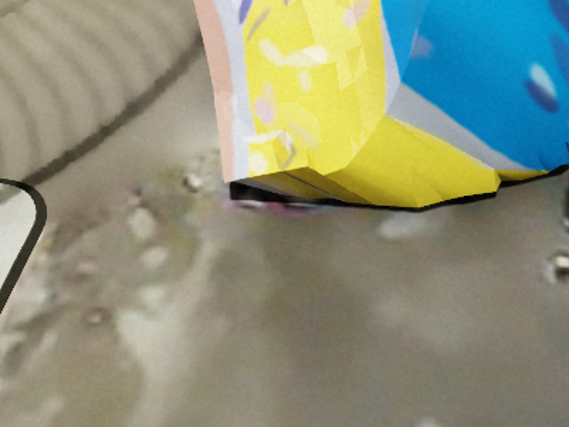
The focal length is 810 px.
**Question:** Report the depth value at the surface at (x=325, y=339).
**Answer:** The camera sees the surface at (x=325, y=339) at a depth of 19.7 cm.

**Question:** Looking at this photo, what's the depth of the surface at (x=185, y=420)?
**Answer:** Relative to the camera, the surface at (x=185, y=420) sits at a depth of 18.6 cm.

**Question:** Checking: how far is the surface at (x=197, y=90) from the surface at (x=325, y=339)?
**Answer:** distance from the surface at (x=197, y=90) to the surface at (x=325, y=339) is roughly 9.3 cm

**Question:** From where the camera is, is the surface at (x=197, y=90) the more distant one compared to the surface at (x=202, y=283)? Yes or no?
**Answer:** Yes

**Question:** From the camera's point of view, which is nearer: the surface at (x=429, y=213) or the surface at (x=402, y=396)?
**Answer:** In this photo, of the surface at (x=429, y=213) and the surface at (x=402, y=396), the one closer to the camera is the surface at (x=402, y=396).

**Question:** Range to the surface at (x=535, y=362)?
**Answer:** The estimated depth of the surface at (x=535, y=362) from the camera is 19.3 cm.

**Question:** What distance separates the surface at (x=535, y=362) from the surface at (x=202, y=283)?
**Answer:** Between the surface at (x=535, y=362) and the surface at (x=202, y=283), the distance is 8.4 cm.

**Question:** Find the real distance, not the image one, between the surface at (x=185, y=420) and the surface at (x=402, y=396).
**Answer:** As the crow flies, the surface at (x=185, y=420) to the surface at (x=402, y=396) is 5.0 cm.

